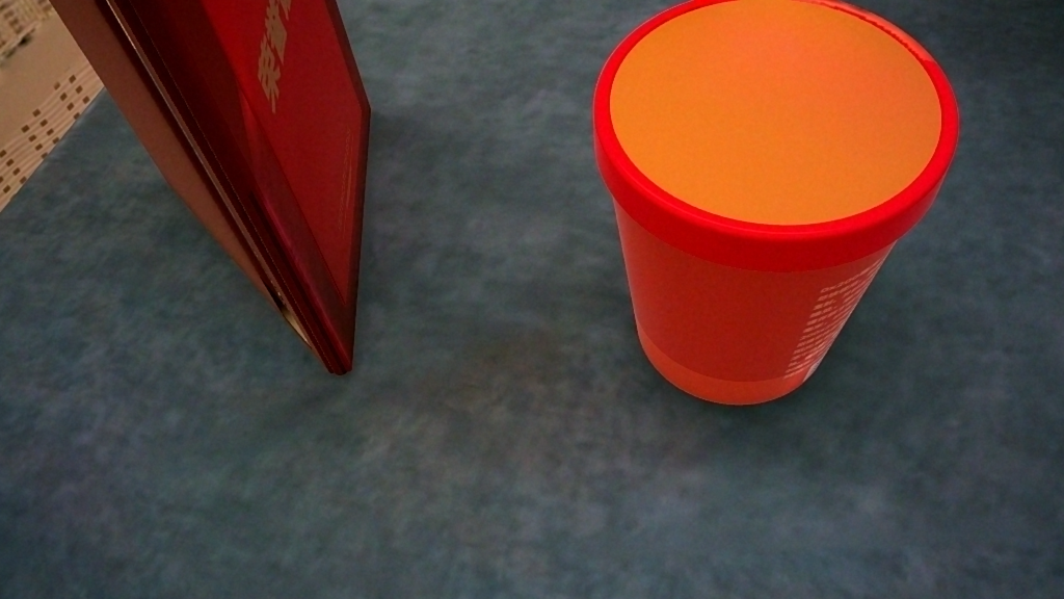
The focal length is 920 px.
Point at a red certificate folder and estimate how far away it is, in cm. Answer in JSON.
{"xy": [240, 112], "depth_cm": 28.3}
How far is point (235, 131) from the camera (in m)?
0.28
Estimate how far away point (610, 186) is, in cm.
28.6
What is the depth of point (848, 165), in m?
0.27
